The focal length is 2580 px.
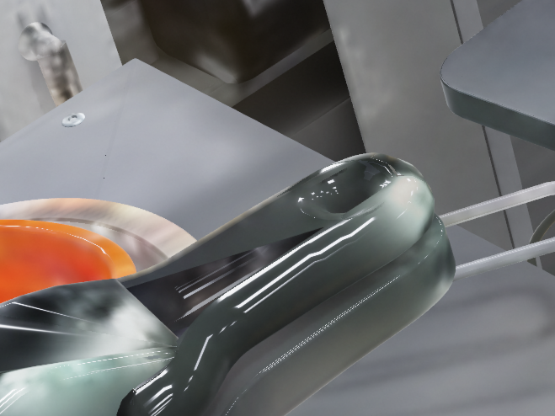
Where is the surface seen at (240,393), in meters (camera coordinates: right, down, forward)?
(-0.007, 0.037, 0.515)

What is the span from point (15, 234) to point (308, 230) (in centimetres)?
14.5

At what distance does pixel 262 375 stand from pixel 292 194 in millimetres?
41

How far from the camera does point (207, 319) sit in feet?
1.680

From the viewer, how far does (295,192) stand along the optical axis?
21.12 inches

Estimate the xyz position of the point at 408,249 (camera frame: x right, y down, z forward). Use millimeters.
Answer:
(27, 9, 537)

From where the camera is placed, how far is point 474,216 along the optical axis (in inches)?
24.88

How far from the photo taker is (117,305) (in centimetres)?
51.4

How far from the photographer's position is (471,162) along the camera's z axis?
2.285m

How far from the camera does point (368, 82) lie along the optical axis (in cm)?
217.9

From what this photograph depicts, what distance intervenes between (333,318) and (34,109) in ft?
4.810

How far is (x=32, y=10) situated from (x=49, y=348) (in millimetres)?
1455

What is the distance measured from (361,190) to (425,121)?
5.584ft

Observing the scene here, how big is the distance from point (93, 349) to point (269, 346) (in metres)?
0.039

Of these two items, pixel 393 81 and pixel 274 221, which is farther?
pixel 393 81

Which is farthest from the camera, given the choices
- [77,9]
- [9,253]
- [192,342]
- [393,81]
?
[393,81]

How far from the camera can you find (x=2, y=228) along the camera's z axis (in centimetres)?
65.3

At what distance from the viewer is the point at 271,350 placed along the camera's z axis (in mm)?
523

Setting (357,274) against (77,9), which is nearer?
(357,274)

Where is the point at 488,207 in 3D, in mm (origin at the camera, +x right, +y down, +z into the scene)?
(51, 0, 631)

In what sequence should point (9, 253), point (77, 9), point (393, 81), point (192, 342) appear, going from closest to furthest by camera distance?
point (192, 342) → point (9, 253) → point (77, 9) → point (393, 81)

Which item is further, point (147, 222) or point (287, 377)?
point (147, 222)

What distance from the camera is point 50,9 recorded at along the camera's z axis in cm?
195.4
